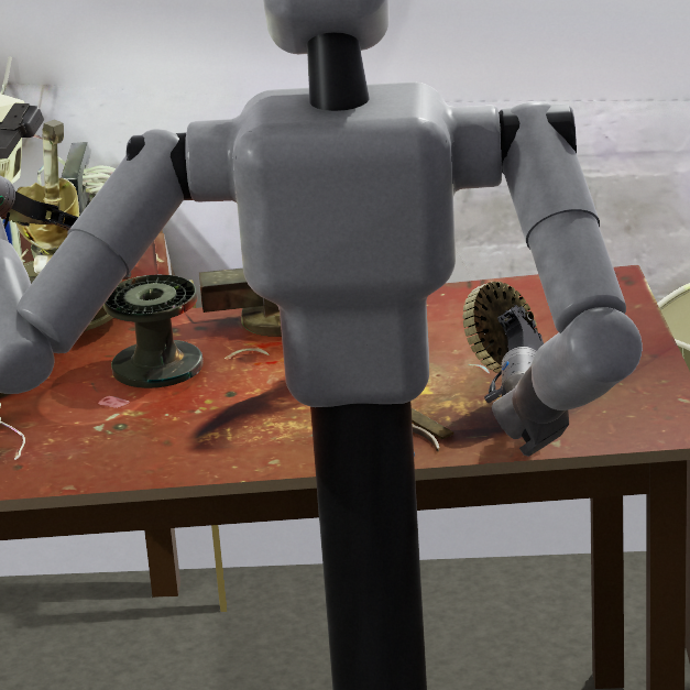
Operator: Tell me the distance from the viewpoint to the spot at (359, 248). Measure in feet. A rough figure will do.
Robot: It's about 8 feet away.
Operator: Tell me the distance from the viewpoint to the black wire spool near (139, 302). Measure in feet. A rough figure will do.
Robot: It's about 10 feet away.
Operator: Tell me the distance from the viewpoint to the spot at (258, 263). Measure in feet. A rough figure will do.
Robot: It's about 8 feet away.
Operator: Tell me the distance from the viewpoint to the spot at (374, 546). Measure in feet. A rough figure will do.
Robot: It's about 9 feet away.
